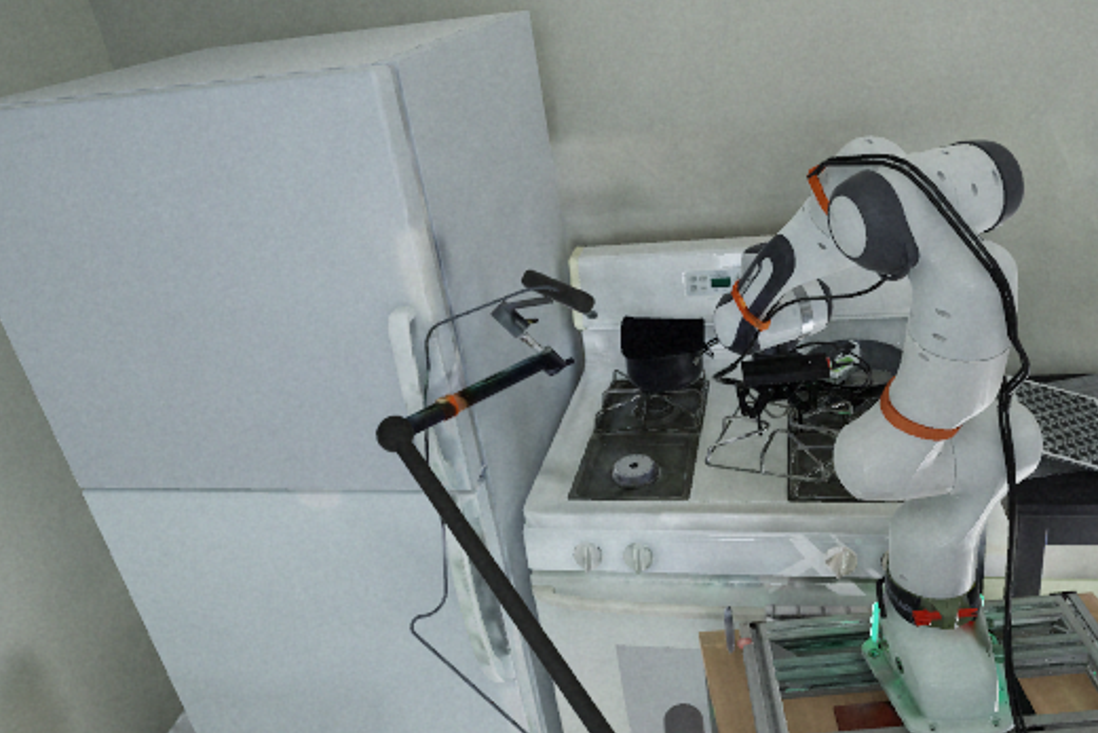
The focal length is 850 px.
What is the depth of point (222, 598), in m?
1.593
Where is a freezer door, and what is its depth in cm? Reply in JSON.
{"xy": [245, 269], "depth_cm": 126.0}
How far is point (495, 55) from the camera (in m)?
1.540
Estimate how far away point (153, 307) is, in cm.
132.2
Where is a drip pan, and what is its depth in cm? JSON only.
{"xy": [680, 455], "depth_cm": 164.9}
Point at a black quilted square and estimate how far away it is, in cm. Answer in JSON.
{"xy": [634, 341], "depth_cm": 176.3}
